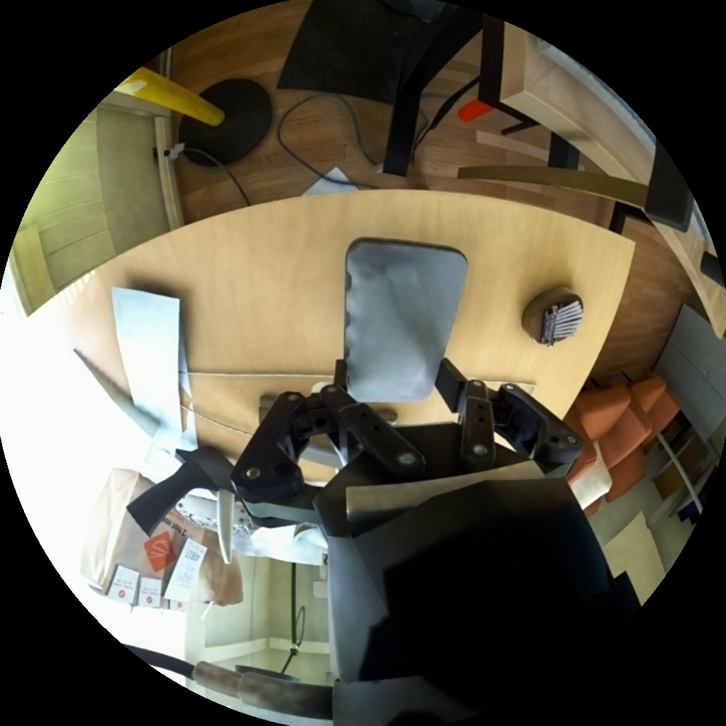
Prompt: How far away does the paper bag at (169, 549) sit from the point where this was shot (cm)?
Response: 33.9cm

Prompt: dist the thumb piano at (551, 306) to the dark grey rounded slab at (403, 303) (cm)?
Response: 14.6cm

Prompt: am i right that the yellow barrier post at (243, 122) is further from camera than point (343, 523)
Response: yes

